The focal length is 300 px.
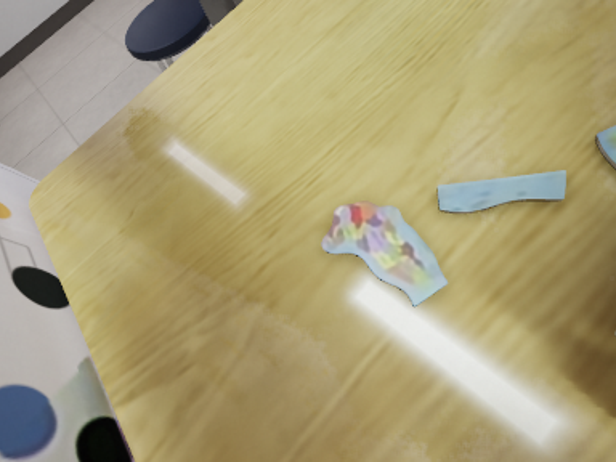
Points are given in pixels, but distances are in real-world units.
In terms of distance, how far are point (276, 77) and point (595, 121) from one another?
19.5cm

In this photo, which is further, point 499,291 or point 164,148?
point 164,148

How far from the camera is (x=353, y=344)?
145 millimetres

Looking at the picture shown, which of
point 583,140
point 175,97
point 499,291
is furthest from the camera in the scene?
point 175,97

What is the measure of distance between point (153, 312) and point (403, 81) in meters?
0.216

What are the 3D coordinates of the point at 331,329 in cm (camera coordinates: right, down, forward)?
(1.0, 4.8, 15.0)

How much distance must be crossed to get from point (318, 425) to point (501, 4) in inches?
10.96

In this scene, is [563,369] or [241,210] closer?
[563,369]

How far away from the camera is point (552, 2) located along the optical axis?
20.3 cm

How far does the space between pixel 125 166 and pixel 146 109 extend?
0.200 ft

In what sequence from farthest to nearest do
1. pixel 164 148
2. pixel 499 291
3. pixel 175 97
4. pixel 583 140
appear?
pixel 175 97 → pixel 164 148 → pixel 583 140 → pixel 499 291

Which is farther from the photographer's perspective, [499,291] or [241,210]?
[241,210]

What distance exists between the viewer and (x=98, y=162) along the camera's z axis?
0.248 m

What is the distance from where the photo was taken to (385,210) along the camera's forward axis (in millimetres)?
166

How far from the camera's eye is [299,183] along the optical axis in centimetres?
19.0

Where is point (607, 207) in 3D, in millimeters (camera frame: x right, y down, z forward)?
(132, -10, 146)

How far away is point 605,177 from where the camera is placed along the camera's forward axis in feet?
0.499

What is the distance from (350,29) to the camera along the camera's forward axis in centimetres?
23.9

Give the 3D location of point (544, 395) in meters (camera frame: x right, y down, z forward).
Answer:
(0.089, 0.063, 0.123)

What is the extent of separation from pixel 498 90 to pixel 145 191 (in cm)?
24.1

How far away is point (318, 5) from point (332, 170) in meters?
0.174

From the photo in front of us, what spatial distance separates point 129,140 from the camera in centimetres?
25.0

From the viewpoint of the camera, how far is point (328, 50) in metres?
0.236
